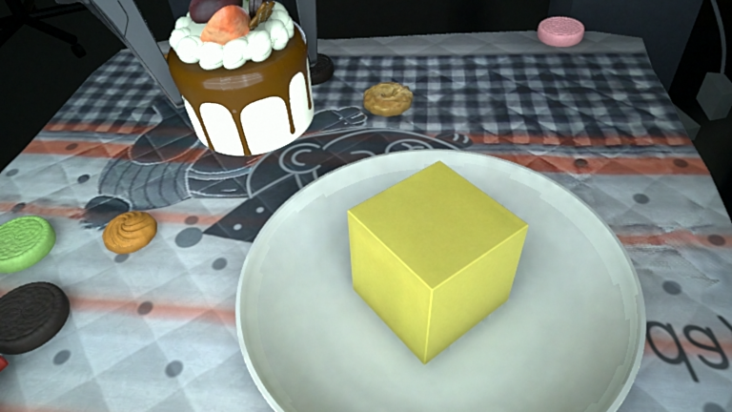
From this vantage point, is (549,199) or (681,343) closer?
(681,343)

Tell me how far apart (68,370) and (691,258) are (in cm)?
33.8

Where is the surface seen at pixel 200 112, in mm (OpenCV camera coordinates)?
(-73, -42, 231)

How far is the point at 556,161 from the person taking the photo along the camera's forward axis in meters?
0.355

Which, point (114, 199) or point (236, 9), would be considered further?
point (114, 199)

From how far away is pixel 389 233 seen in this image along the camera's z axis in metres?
0.230

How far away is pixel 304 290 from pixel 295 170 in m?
0.112

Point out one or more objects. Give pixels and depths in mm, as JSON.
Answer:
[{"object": "dark chocolate cookie", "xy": [47, 316], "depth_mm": 281}, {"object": "green round disc", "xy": [15, 255], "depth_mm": 316}, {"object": "orange cookie", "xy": [129, 237], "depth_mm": 321}, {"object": "chocolate drip cake", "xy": [251, 104], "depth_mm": 225}, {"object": "yellow cube", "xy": [465, 247], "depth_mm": 223}, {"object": "ring-shaped cookie", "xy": [397, 101], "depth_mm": 405}]

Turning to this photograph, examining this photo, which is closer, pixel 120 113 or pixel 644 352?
pixel 644 352

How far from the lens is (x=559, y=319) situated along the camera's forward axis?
26.1 cm

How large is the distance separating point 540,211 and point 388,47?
25.1 centimetres

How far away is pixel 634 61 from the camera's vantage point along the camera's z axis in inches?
17.20

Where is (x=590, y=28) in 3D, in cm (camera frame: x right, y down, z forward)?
(26.9, -21.3, 62.6)

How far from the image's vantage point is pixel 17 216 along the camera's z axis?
1.168 feet

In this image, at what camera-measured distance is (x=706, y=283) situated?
10.90 inches

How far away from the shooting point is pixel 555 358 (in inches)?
9.67

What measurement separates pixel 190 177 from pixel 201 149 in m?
0.033

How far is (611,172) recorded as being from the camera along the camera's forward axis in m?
0.343
